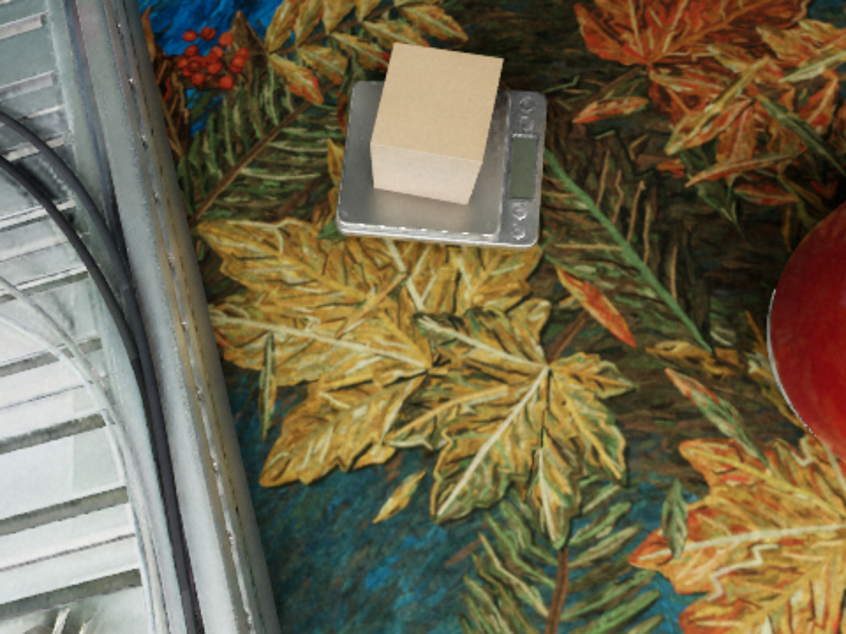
The z-distance from the camera to the wooden block at pixel (427, 138) is 294 millimetres.
To fit around the wooden block at pixel (427, 138), the fingers should spread 59 millimetres.
